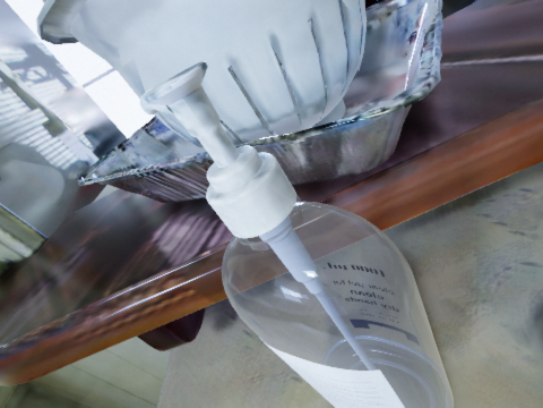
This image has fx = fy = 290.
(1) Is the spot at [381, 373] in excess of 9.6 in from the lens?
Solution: no
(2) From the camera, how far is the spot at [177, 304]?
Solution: 8.9 in
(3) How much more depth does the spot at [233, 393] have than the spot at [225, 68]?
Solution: 4.6 in
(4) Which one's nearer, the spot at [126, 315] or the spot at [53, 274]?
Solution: the spot at [126, 315]
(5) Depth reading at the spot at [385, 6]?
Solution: 12.0 in
